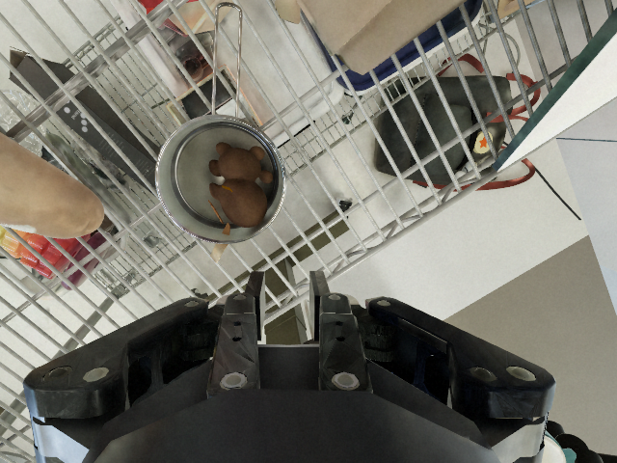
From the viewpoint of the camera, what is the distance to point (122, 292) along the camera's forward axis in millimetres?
889

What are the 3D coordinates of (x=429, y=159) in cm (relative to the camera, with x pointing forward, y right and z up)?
(28.2, 10.5, 6.4)

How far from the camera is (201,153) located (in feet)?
0.804

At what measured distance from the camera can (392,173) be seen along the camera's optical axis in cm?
95.2

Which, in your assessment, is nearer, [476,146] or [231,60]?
[231,60]

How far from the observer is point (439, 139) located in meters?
0.865

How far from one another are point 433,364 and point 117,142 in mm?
755

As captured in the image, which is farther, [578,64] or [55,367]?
[578,64]

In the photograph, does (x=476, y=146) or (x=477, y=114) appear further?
(x=476, y=146)

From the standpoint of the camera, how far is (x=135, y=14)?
545 mm

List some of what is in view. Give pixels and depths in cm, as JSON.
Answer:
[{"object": "brown plush toy", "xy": [244, 193], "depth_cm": 23.2}, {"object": "toy bread", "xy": [36, 193], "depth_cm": 18.8}, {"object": "white board", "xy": [605, 55], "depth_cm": 16.1}]

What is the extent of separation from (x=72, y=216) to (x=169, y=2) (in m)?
0.165

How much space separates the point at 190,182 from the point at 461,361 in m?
0.229

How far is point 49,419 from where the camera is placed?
7.1 centimetres

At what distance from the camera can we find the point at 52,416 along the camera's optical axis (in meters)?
0.070

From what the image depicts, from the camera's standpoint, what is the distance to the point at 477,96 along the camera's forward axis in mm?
860

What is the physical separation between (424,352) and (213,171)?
0.194 meters

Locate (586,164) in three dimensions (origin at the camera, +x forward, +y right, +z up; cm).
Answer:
(102.7, 85.4, 20.8)
